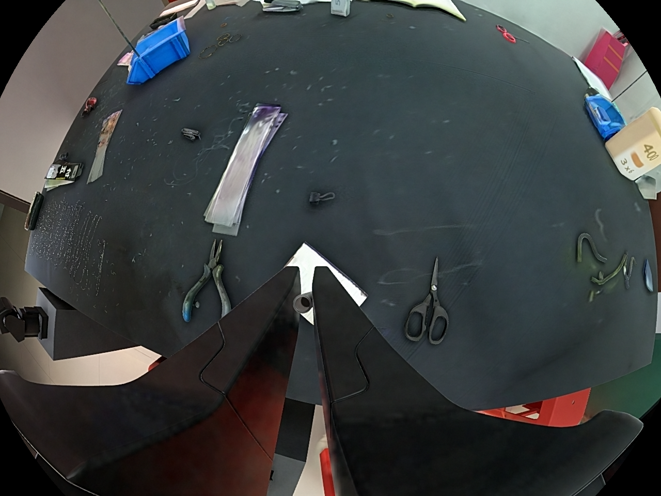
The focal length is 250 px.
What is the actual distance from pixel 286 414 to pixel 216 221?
0.379 m

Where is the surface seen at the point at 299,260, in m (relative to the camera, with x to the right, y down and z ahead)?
(-0.037, 0.015, 0.301)

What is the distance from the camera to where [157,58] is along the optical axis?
0.379m

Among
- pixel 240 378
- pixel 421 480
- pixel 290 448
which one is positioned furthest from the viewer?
pixel 290 448

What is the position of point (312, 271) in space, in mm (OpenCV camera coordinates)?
(-21, 28, 297)

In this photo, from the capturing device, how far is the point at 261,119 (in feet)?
1.199

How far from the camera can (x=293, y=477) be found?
0.265 m

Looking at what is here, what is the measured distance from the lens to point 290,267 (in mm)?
73

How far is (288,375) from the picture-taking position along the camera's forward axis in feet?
0.198

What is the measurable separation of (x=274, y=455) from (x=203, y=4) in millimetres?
1243

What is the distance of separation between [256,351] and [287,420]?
0.467 meters

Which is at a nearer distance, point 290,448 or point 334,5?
point 290,448

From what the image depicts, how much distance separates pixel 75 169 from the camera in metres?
0.360

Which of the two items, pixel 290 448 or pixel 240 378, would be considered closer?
pixel 240 378

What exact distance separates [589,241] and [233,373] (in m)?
0.631

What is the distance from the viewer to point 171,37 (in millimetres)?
346

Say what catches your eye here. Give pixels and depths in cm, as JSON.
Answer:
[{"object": "blue plastic bin", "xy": [169, 41], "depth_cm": 35.4}, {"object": "pliers", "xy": [215, 262], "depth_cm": 31.7}, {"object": "black scissors", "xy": [436, 310], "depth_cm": 30.6}]

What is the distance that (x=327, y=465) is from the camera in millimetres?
772
